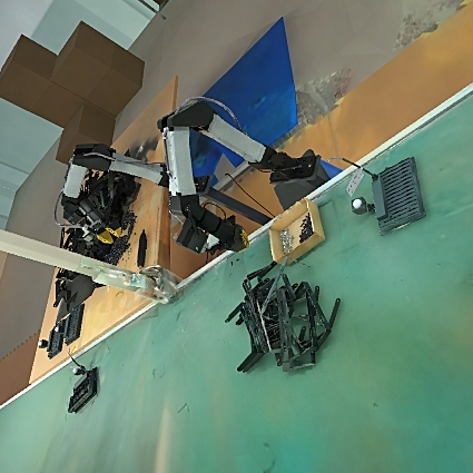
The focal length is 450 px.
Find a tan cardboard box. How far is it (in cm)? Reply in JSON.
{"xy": [296, 217], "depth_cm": 137.9}
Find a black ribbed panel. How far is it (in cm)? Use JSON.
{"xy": [401, 180], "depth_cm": 113.5}
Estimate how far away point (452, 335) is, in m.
0.926
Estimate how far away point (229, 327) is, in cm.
143.9
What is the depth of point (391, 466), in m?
0.921
